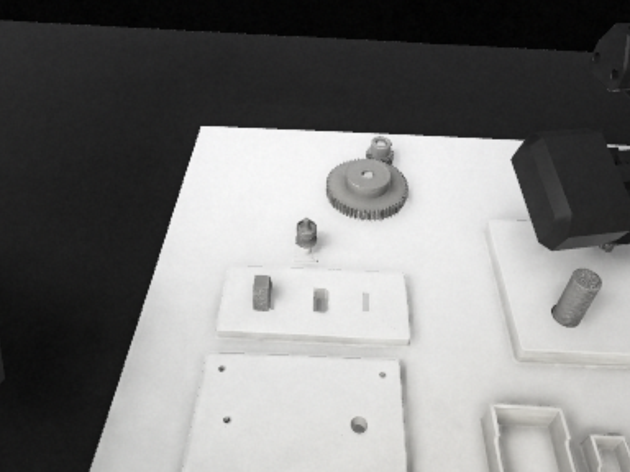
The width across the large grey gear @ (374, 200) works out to 2.4 in.
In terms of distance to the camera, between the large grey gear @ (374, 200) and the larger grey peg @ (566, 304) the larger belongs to the large grey gear.
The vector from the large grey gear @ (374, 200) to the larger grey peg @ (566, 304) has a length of 5.9 in.
